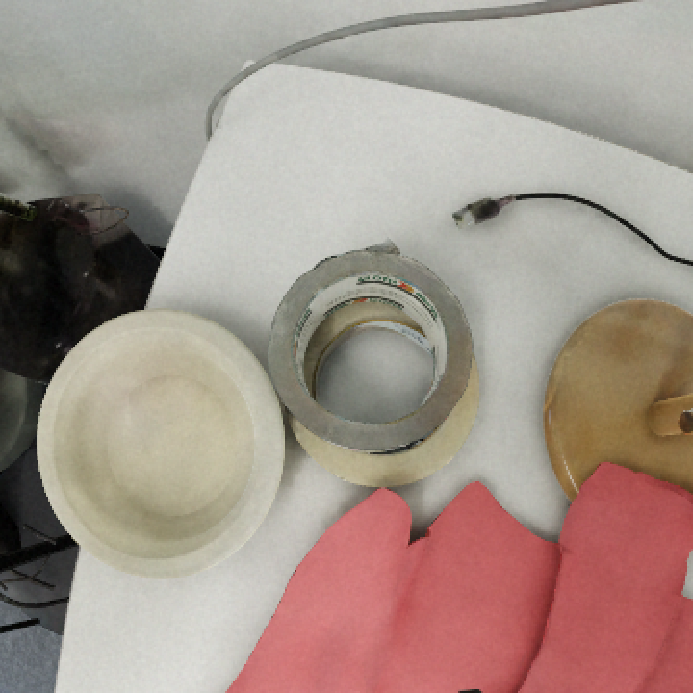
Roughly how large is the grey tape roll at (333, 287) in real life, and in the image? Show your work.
Physical size: about 10.2 cm
Edge pixels: (298, 279), (442, 423)
Size in pixels = sqrt((442 - 298)^2 + (423 - 279)^2) = 204 px
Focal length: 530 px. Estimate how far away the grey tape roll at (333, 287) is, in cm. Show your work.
Depth = focal length * physical size / size in pixels = 530 * 10.2 / 204 = 26.5 cm
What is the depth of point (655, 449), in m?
0.305
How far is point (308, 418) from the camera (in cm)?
25.6
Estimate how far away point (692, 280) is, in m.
0.344
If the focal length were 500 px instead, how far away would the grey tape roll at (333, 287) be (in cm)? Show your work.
Depth = focal length * physical size / size in pixels = 500 * 10.2 / 204 = 25.0 cm
